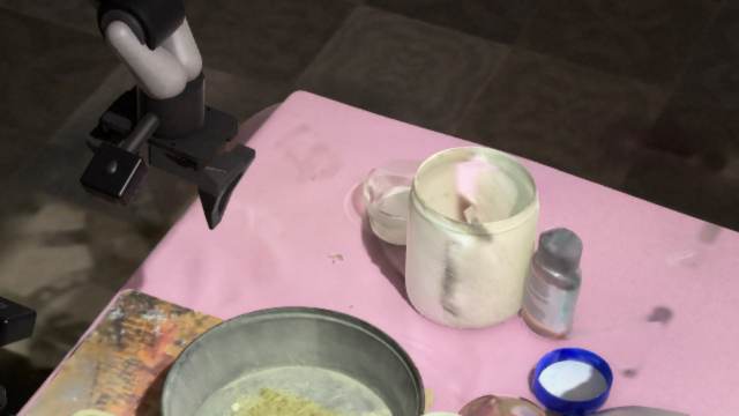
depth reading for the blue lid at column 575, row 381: 172 cm.
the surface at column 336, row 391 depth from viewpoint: 170 cm.
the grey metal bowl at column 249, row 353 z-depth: 171 cm.
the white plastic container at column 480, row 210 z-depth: 182 cm.
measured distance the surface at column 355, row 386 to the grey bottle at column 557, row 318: 20 cm.
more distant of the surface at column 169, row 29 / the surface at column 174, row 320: The surface at column 174, row 320.
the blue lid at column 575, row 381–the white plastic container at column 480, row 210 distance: 21 cm.
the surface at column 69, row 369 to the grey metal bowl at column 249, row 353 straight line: 17 cm.
